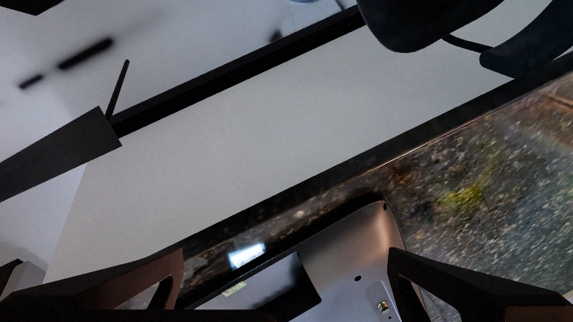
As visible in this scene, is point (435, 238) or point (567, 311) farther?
point (435, 238)

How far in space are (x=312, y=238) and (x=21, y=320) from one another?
27.9cm

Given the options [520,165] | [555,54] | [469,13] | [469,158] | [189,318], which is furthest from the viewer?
[469,13]

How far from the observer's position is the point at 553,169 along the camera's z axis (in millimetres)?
431

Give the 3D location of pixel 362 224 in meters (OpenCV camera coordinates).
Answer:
(0.079, 0.066, 0.332)

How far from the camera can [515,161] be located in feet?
1.298

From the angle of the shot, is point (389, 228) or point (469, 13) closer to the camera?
point (389, 228)

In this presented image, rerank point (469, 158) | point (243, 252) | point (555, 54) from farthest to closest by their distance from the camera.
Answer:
point (555, 54)
point (469, 158)
point (243, 252)

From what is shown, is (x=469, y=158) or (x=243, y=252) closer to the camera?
(x=243, y=252)

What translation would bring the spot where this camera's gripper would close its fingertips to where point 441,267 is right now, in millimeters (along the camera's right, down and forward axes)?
(54, -11, -45)

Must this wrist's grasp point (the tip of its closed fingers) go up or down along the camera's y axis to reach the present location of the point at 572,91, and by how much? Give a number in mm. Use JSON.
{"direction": "up", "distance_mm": 125}

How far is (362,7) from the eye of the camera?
596 mm

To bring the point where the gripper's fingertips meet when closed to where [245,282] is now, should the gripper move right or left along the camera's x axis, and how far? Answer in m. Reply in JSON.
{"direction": "left", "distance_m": 0.043}

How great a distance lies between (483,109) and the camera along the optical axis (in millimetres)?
338

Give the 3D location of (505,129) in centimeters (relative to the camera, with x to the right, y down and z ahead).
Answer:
(24.3, -3.5, 35.8)

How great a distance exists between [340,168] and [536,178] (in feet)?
0.949

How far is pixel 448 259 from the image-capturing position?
475 mm

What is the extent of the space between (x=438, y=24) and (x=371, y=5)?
0.535 feet

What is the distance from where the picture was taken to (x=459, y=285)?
96mm

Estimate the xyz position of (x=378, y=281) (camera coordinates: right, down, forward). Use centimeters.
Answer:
(10.4, 13.6, 36.4)

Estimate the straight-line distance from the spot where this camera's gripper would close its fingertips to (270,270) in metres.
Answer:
0.194

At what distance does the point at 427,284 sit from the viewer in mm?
116

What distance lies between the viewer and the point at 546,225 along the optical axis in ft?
1.678

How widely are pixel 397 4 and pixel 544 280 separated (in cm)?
60.8

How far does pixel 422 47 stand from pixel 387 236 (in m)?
0.483

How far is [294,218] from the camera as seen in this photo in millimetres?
332

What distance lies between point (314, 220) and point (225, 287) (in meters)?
0.116
